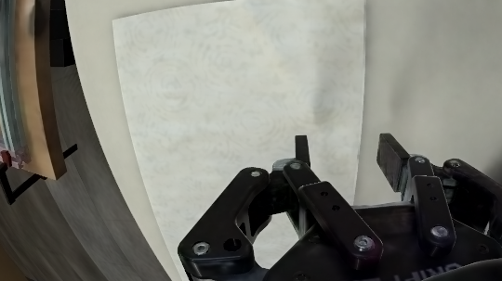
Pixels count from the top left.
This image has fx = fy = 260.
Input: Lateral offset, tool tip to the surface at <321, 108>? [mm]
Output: 12 millimetres to the left
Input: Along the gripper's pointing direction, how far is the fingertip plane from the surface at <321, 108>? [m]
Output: approx. 0.021 metres
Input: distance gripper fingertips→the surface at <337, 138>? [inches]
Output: approx. 0.9 inches
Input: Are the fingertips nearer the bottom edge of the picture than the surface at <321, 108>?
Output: yes
